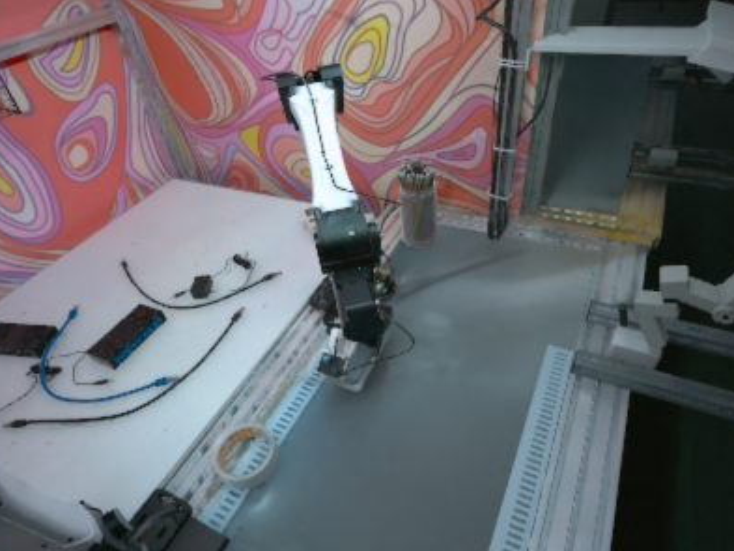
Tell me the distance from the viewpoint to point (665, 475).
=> approximately 1311 mm
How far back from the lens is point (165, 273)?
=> approximately 1067 mm
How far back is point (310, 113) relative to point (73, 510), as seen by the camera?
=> approximately 162 mm
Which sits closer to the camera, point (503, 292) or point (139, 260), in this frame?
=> point (503, 292)
